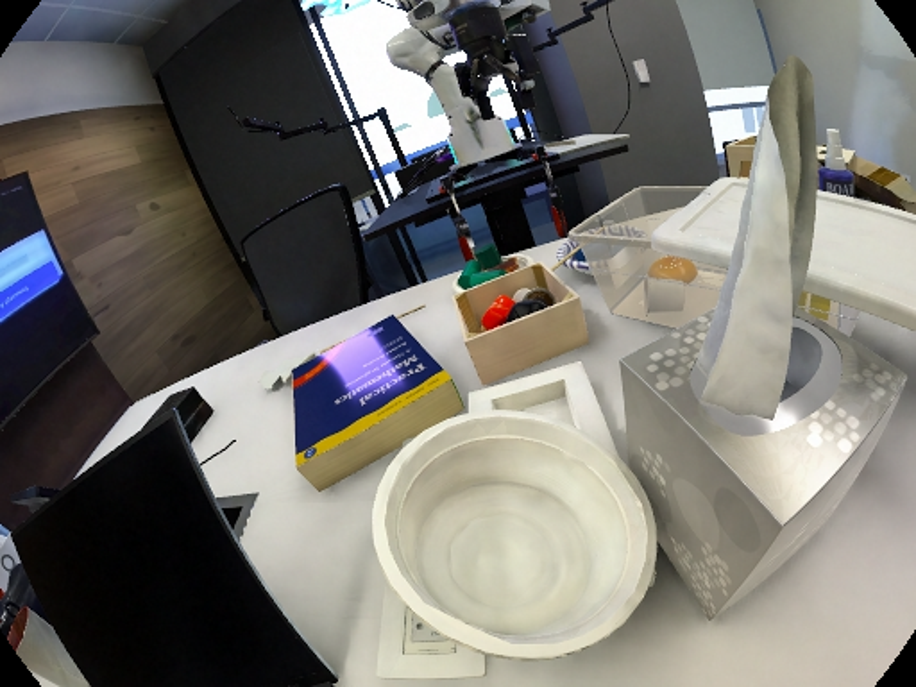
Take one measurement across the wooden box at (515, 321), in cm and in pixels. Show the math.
Real span ≈ 13.0 cm
Edge pixels: (465, 341), (579, 296)
Apparent span = √((579 - 465)² + (341 - 296)²) = 123 px
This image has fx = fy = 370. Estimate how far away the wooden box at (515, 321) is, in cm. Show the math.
Distance from the camera = focal length × real span / apparent span = 370 × 13.0 / 123 = 39.1 cm
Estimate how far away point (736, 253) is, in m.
0.119
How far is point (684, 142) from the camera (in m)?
1.434
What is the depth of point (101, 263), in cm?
118.5
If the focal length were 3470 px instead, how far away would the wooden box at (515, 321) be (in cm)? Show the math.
Distance from the camera = focal length × real span / apparent span = 3470 × 13.0 / 123 = 366.7 cm
